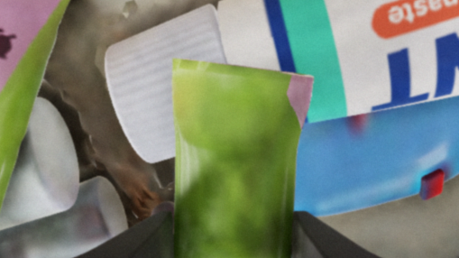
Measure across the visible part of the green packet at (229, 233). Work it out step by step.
Physical size ≈ 2.4 cm
Edge pixels: (174, 233), (292, 235)
Size in the image = √((292 − 174)² + (235 − 233)²) = 118 px
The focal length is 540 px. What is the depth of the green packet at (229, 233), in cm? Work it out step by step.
Depth = focal length × physical size / size in the image = 540 × 2.4 / 118 = 11.0 cm
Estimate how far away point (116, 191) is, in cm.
18.3
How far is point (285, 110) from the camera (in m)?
0.098
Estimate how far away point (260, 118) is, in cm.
9.8
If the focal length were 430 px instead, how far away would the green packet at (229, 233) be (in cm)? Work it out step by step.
Depth = focal length × physical size / size in the image = 430 × 2.4 / 118 = 8.7 cm
